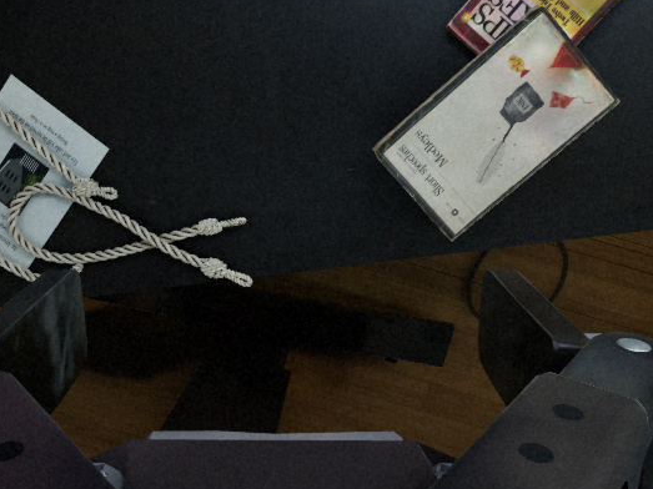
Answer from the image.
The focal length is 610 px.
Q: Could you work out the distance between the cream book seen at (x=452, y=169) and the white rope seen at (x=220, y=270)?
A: 0.265 m
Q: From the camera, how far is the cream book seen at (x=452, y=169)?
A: 0.530 m
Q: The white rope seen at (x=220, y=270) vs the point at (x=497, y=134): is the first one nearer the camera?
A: Nope
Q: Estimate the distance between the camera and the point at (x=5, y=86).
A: 0.628 m
